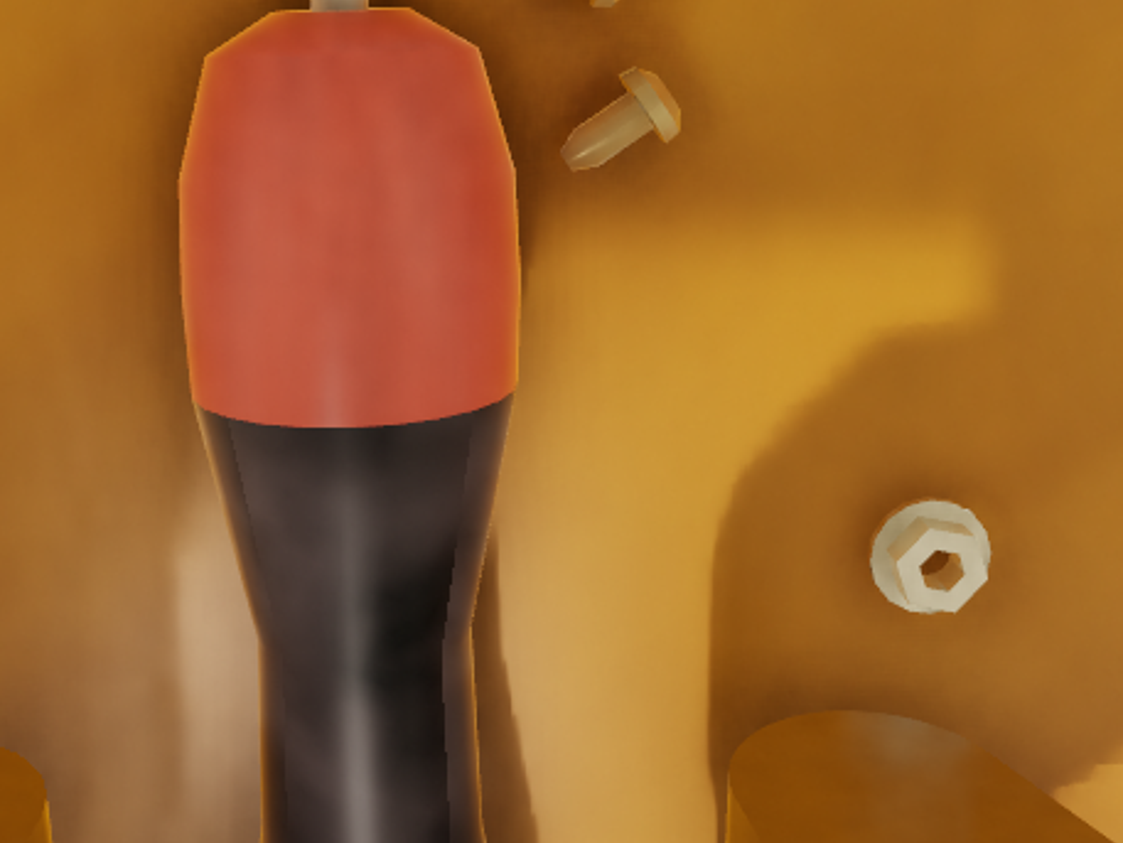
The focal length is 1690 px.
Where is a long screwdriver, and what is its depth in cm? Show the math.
Location: (377, 831)
Edges: (189, 360), (517, 358)
Size in pixels = √((517 − 189)² + (360 − 358)²) = 328 px
Real size ≈ 2.4 cm
Distance from the camera = focal length × real size ÷ size in pixels = 1690 × 2.4 ÷ 328 = 12.4 cm
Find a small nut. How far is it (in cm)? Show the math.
Location: (905, 524)
Edges: (887, 597), (970, 513)
Size in pixels = √((970 − 887)² + (597 − 513)²) = 118 px
Real size ≈ 1.0 cm
Distance from the camera = focal length × real size ÷ size in pixels = 1690 × 1.0 ÷ 118 = 14.3 cm
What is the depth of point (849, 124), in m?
0.140
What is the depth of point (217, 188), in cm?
11.7
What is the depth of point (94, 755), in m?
0.154
